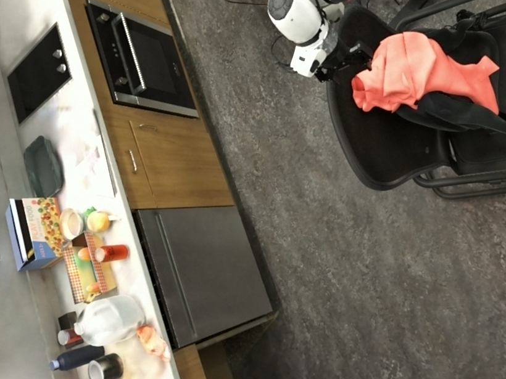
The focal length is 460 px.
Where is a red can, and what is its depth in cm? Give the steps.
Location: (120, 252)
Opposite edges: (95, 255), (128, 250)
Apparent size = sqrt((128 - 95)^2 + (255 - 250)^2) = 33 px
Physical size ≈ 12.9 cm
Distance from the camera = focal length * physical size / apparent size = 460 * 12.9 / 33 = 179.8 cm
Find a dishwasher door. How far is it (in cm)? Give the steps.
Location: (232, 293)
Opposite edges: (188, 208), (224, 329)
Apparent size = sqrt((224 - 188)^2 + (329 - 208)^2) = 126 px
Physical size ≈ 59.4 cm
Distance from the camera = focal length * physical size / apparent size = 460 * 59.4 / 126 = 216.9 cm
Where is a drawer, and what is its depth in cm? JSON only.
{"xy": [136, 173], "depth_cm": 205.6}
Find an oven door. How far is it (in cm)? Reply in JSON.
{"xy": [149, 64], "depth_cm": 243.7}
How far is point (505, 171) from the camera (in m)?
1.292
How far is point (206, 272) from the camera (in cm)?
212.4
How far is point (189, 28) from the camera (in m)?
2.861
